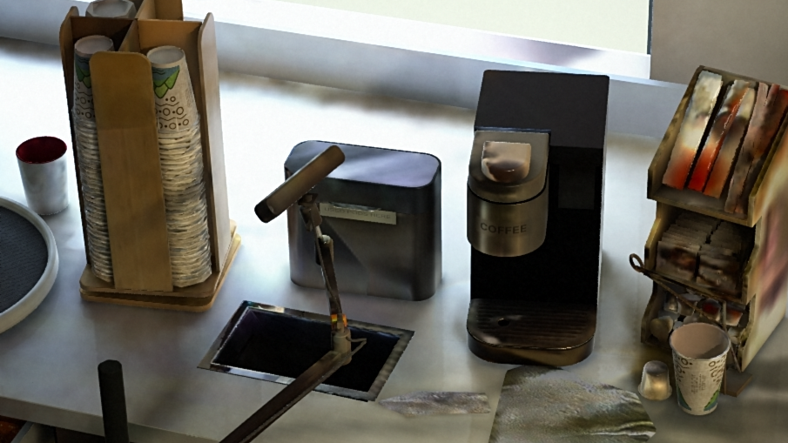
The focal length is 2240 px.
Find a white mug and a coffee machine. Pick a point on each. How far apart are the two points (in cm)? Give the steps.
White mug: at (47, 198), depth: about 378.0 cm
Coffee machine: at (549, 273), depth: about 347.4 cm
Offset across the image: about 84.3 cm
Depth offset = 378.0 - 347.4 = 30.6 cm
Straight-line distance = sqrt(offset across the image^2 + depth offset^2) = sqrt(84.3^2 + 30.6^2) = 89.7 cm
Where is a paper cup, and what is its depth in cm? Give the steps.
Location: (696, 386)
Opposite edges: (700, 323), (700, 415)
Size in the image = 415 - 323 = 92 px
Real size: about 13.7 cm
Depth = focal length * real size / size in the image = 2240 * 13.7 / 92 = 333.6 cm
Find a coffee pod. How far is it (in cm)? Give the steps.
Location: (656, 390)
Opposite edges: (655, 360), (655, 401)
Size in the image = 401 - 360 = 41 px
Real size: about 6.1 cm
Depth = focal length * real size / size in the image = 2240 * 6.1 / 41 = 333.3 cm
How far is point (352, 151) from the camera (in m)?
3.549
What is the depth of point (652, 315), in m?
3.465
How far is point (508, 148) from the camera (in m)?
3.303
